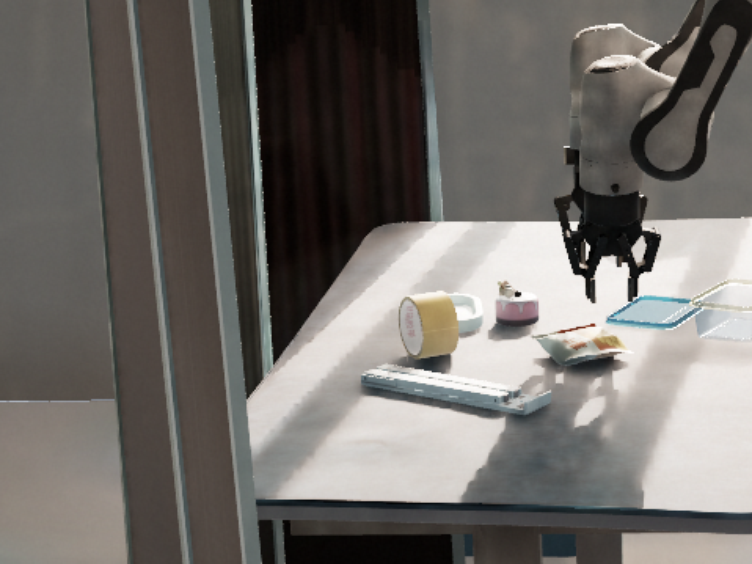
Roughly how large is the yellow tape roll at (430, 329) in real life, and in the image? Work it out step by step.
True size ≈ 8.9 cm
Opposite edges: (423, 294), (434, 356)
Size in the image = √((434 − 423)² + (356 − 294)²) = 63 px
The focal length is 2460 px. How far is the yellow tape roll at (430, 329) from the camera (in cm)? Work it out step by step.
Distance from the camera = focal length × true size / size in the image = 2460 × 8.9 / 63 = 347.5 cm
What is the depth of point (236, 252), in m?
3.690
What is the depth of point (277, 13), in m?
4.174
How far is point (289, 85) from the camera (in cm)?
420.7
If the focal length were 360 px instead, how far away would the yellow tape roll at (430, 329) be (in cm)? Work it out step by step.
Distance from the camera = focal length × true size / size in the image = 360 × 8.9 / 63 = 50.9 cm
